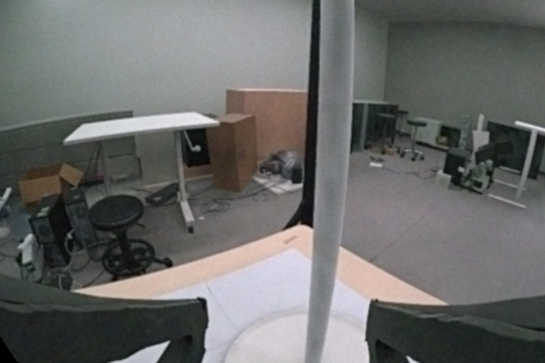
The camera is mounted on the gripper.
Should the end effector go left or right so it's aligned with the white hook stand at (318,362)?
Right for the white hook stand at (318,362).

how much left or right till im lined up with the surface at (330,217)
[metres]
0.022 m to the right.

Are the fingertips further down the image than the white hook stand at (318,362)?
Nope.

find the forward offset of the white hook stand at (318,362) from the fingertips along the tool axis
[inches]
Roughly 5.6 in.

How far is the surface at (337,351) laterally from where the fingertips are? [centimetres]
Should be 5.1 cm to the right.

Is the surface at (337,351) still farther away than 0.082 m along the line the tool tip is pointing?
Yep

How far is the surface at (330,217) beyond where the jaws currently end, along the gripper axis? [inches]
About 3.1 in along the axis.

